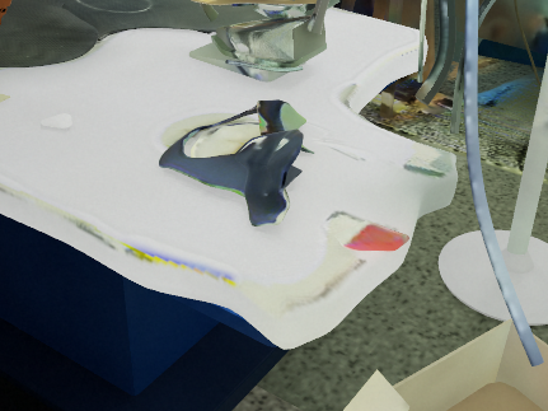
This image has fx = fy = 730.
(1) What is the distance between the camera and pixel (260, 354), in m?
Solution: Around 1.58m
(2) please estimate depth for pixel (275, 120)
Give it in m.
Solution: Around 0.93m
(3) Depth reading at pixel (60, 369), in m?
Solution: Around 1.53m
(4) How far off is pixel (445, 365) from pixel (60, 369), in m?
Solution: Around 0.96m
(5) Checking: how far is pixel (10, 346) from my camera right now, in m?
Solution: Around 1.58m
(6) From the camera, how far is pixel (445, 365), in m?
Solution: Around 0.82m
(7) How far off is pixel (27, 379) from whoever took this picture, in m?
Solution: Around 1.50m
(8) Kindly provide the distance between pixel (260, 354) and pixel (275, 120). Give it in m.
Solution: Around 0.78m
